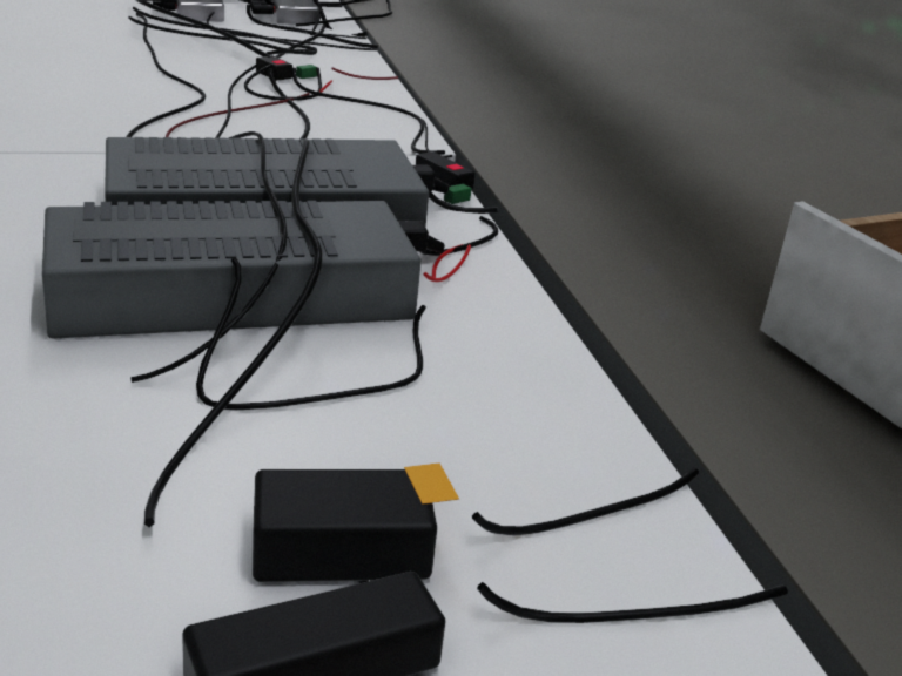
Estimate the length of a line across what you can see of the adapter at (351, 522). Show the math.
Actual span ≈ 8.3 cm
Edges: (253, 524), (435, 521)
Span in the image = √((435 - 253)² + (524 - 521)²) = 182 px
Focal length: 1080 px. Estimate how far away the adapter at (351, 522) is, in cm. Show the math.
Distance from the camera = focal length × actual span / span in the image = 1080 × 8.3 / 182 = 49.3 cm
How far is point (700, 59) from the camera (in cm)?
148.3
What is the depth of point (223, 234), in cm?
72.2
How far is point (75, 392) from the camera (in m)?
0.628
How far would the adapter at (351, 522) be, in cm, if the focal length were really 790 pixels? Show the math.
Distance from the camera = focal length × actual span / span in the image = 790 × 8.3 / 182 = 36.0 cm
